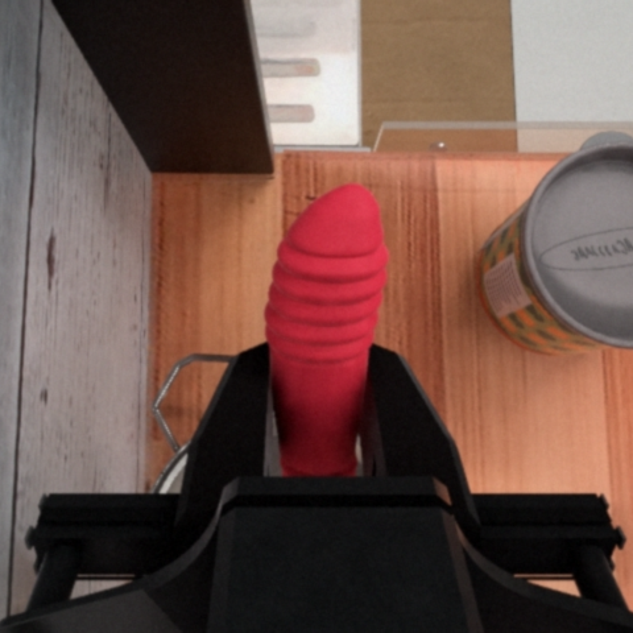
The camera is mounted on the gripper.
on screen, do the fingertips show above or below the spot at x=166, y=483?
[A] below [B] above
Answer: B
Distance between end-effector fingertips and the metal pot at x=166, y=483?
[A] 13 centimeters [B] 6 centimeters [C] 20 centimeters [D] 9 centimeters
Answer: D
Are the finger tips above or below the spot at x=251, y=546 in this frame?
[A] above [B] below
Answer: A
